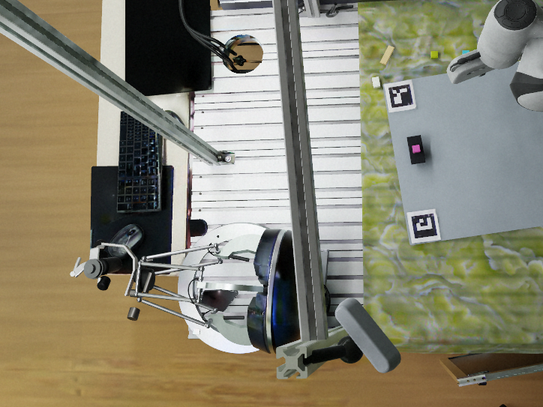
Query: Is the spot at pixel [407, 221] less than 3 ft out from the lens?
Result: Nope
Query: Compute the depth of the laptop near [162, 58] in camera coordinates. Round it. Tell me briefly.
Result: Maybe 5 ft.
Query: Please estimate how far the laptop near [162, 58] lies from the spot at pixel [468, 388]. Round it. Tell me briefly.
Result: Estimated: 5 ft.
Query: how far is the spot at pixel [407, 221] from the spot at pixel [325, 382] in real life
Round it. Tell me briefly.
Result: Somewhere around 3 ft.
Query: If you measured from the camera, would the spot at pixel [267, 184] or the spot at pixel [325, 382] be closer? Tell me briefly.
Result: The closer one is the spot at pixel [267, 184].
Query: Which of these is closer to the viewer: the spot at pixel [321, 160] or the spot at pixel [468, 388]? Tell me briefly.
Result: It's the spot at pixel [321, 160].
Query: So how far is the spot at pixel [205, 169] from the spot at pixel [321, 160]? Round it. Tell me briefly.
Result: approx 1 ft
Query: the spot at pixel [205, 169] further than 2.7 ft from cam
Result: Yep
